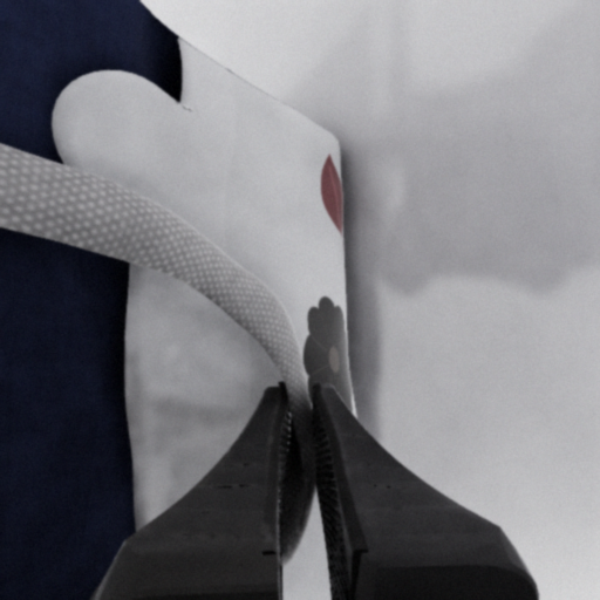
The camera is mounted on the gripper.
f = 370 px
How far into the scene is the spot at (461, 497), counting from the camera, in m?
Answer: 0.164 metres
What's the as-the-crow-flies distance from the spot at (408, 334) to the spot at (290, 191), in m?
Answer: 0.089 metres
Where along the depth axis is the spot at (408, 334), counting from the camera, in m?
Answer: 0.181 metres
